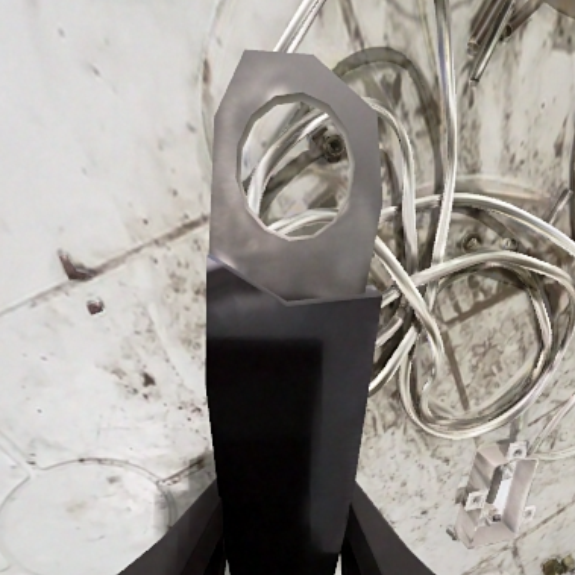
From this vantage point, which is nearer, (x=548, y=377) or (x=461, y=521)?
(x=548, y=377)

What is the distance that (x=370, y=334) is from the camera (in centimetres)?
6.8

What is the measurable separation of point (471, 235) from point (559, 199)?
59 mm

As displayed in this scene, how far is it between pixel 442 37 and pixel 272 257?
13.9cm

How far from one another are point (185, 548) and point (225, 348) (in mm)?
37

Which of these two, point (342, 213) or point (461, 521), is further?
point (461, 521)

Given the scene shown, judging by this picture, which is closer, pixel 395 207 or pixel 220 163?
pixel 220 163

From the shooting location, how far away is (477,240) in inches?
7.75

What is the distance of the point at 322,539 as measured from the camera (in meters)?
0.081

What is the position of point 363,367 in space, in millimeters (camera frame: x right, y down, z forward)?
(15, 17, 70)

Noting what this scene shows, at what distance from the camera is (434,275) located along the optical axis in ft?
0.548

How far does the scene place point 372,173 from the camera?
0.210 feet

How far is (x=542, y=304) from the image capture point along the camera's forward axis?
0.710 ft

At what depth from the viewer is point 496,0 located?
0.551 feet

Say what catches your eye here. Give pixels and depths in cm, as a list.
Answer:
- white plastic box (509,516): 25.2 cm
- thin metal rod (537,0): 17.2 cm

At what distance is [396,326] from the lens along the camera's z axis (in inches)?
7.07

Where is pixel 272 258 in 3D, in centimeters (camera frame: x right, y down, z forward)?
(-0.3, -0.5, 6.8)
